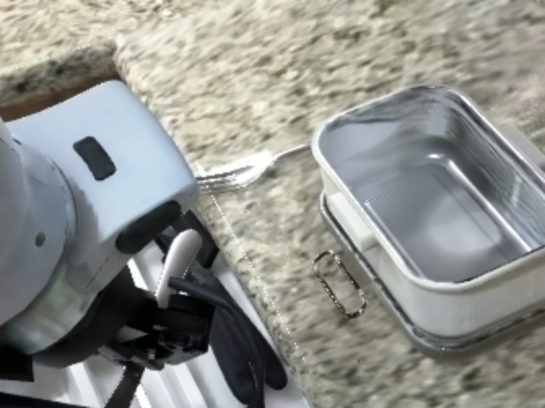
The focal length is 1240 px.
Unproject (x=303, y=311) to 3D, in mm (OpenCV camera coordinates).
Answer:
(21, 72, 836)

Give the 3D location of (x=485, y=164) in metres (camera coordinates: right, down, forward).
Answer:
(0.148, -0.027, 0.860)

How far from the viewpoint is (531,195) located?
0.813 meters

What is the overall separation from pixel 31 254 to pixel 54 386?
502mm

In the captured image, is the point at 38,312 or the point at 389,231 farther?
the point at 389,231

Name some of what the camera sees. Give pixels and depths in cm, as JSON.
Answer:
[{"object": "lid", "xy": [360, 269], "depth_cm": 83.3}, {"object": "rectangular container", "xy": [443, 231], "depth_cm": 85.2}]

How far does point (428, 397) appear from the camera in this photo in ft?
2.522

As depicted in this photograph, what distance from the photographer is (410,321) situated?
2.612ft

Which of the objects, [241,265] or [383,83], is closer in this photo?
[241,265]

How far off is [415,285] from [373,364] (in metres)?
0.070

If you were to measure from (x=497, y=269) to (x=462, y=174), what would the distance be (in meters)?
0.159

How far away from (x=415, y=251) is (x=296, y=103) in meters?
0.210

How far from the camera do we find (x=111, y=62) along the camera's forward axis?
3.607 ft

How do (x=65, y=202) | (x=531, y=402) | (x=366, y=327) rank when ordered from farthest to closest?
(x=366, y=327)
(x=531, y=402)
(x=65, y=202)

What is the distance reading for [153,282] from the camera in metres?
1.028

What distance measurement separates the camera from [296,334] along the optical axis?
2.699 ft

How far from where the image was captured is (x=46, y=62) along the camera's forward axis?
1.087 metres

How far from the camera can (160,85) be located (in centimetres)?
104.1
